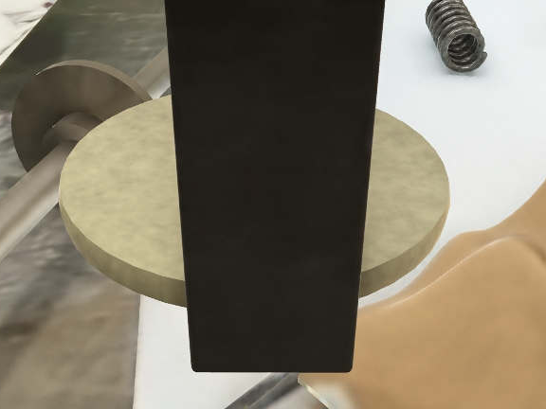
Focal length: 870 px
is point [112, 218] more distant from the lens than the metal spring near [457, 26]
True or false?
Answer:
false
Please compute the straight-line distance between the metal spring near [457, 26] and point [301, 33]. Answer in m. Roughly is fine.
Answer:
0.39
What's the z-distance of point [130, 174] from the camera, in m? Roughly is fine.
Answer:
0.15
please estimate depth for point [329, 318]
Answer in m. Roughly is fine.
Answer:
0.12
How far apart, point to point, are point [214, 39] and point [306, 369], in m? Roughly is fine.
Answer:
0.05
